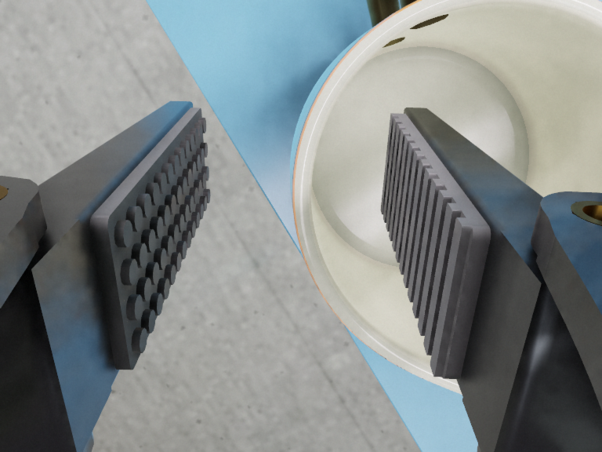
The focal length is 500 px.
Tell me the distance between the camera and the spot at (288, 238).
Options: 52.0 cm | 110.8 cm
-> 110.8 cm
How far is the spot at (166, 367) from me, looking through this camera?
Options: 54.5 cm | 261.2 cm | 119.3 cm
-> 119.3 cm
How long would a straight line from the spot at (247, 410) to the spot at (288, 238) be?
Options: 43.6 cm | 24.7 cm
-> 43.6 cm
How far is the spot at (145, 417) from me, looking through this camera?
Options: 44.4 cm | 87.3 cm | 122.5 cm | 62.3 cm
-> 122.5 cm
